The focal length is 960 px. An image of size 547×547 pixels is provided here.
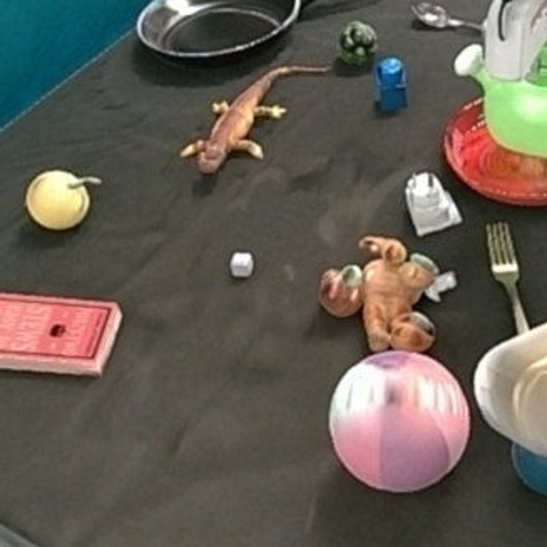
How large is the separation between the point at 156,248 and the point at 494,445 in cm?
43.5

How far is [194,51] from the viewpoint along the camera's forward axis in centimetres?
133.8

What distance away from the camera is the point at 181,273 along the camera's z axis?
1.02 metres

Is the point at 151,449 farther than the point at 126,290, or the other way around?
the point at 126,290

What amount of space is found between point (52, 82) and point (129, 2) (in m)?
0.18

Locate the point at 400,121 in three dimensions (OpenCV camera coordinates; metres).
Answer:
(0.154, -0.184, 1.146)

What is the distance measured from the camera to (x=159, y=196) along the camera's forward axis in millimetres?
1117

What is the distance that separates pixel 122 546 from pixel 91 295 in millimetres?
303

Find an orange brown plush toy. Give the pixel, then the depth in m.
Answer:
(343,293), 0.903 m

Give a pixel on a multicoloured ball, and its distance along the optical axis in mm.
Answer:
(419, 427), 720 mm

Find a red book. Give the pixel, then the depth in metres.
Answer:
[51,345], 0.948 metres

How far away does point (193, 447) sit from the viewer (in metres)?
0.85

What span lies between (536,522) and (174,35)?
0.90m

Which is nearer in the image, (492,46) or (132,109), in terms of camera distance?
(492,46)

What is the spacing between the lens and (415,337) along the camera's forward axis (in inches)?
33.57

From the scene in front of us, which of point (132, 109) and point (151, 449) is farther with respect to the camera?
point (132, 109)

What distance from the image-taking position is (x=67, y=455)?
0.87 metres

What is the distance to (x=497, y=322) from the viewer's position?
895 millimetres

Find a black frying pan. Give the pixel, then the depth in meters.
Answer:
(246, 22), 1.374 meters

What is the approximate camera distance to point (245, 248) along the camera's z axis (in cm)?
102.8

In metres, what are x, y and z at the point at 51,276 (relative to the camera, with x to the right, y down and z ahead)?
(-0.238, 0.003, 1.048)

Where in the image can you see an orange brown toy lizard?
(238, 122)
